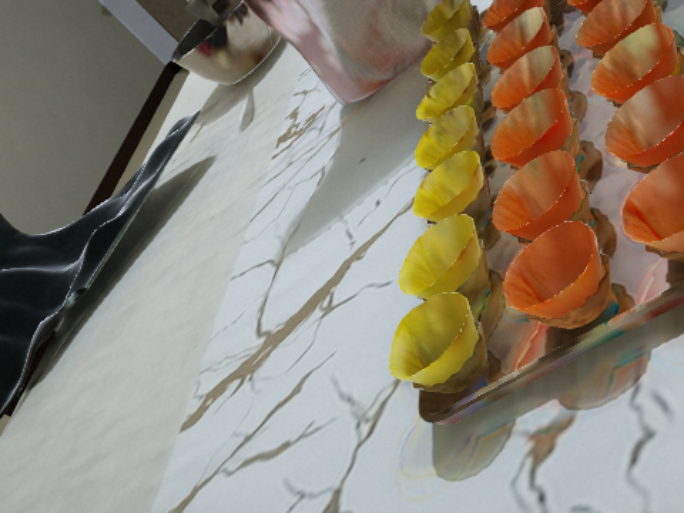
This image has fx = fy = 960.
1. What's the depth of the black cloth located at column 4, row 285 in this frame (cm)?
97.5 centimetres.
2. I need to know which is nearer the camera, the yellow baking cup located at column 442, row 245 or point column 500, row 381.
Point column 500, row 381.
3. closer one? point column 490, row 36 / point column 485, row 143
Point column 485, row 143.
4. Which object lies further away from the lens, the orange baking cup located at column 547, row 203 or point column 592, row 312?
The orange baking cup located at column 547, row 203.
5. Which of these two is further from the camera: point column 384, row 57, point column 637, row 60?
Point column 384, row 57.
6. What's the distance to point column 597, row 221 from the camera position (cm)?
40.1 centimetres.
